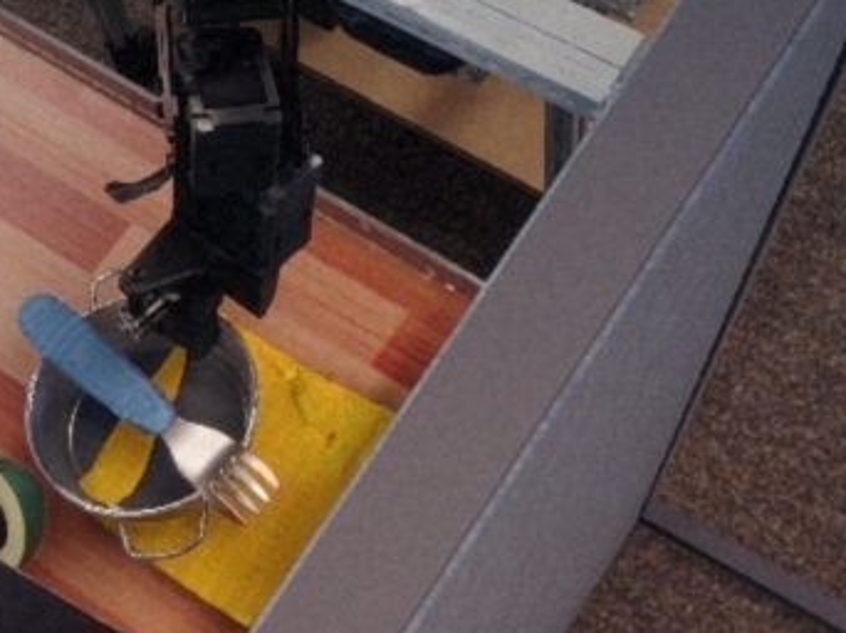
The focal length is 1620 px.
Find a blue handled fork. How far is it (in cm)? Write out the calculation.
Pixel: (119, 384)
Opposite edges: (27, 299), (224, 472)
Size in pixels = sqrt((224 - 27)^2 + (472 - 299)^2) = 262 px
Real size: about 11.1 cm
Distance = focal length * real size / size in pixels = 1620 * 11.1 / 262 = 68.6 cm
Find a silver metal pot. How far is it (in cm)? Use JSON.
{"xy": [55, 433], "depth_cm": 68.3}
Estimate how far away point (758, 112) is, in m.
0.442
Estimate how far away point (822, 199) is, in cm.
123.3
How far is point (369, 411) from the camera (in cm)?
67.0
